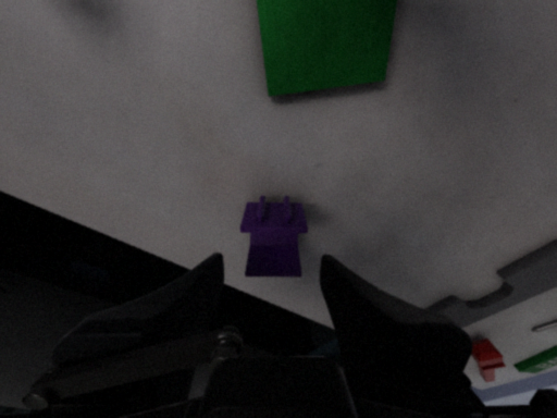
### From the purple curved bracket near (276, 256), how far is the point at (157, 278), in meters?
Approx. 0.332 meters

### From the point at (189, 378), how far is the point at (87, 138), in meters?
Approx. 0.156 meters

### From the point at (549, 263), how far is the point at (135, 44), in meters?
Approx. 0.376 meters

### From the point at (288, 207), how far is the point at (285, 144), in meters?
Approx. 0.044 meters

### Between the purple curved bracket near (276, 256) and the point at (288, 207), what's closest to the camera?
The point at (288, 207)

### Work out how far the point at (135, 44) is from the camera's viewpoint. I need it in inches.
Approx. 3.9 inches

